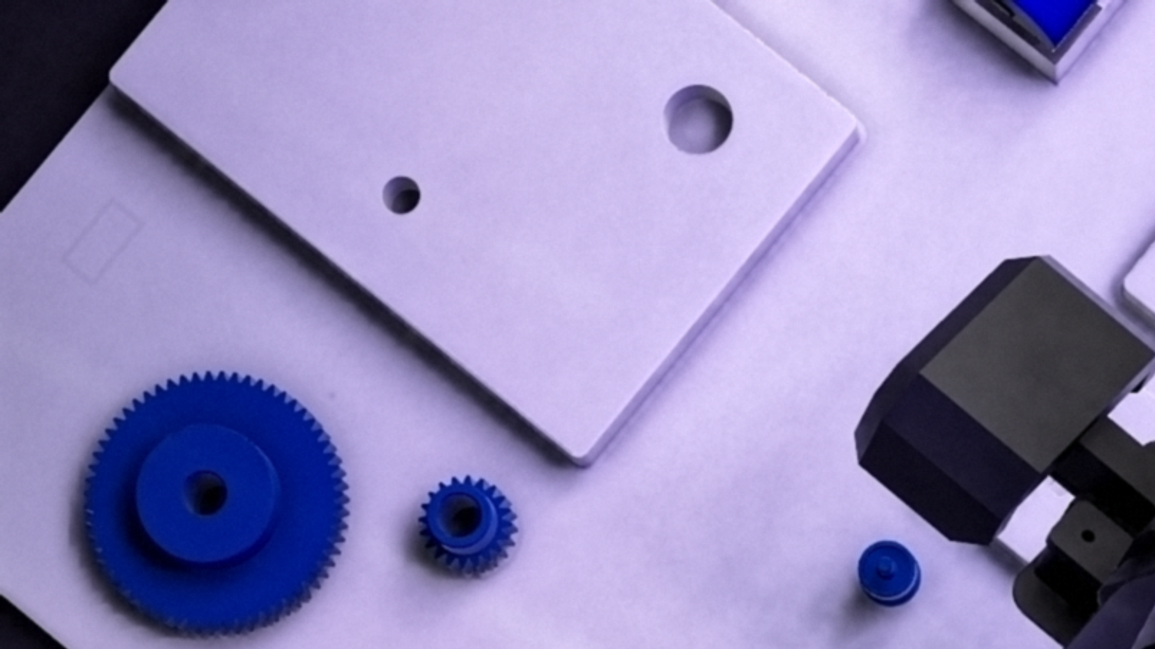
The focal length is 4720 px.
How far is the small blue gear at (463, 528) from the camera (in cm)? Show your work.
Real size ≈ 2.2 cm
Opposite edges: (434, 554), (502, 495)
Size in pixels = sqrt((502 - 434)^2 + (554 - 495)^2) = 90 px
Distance = focal length * real size / size in pixels = 4720 * 2.2 / 90 = 115.4 cm
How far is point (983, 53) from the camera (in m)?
1.138
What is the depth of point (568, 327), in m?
1.122
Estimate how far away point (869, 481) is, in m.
1.128
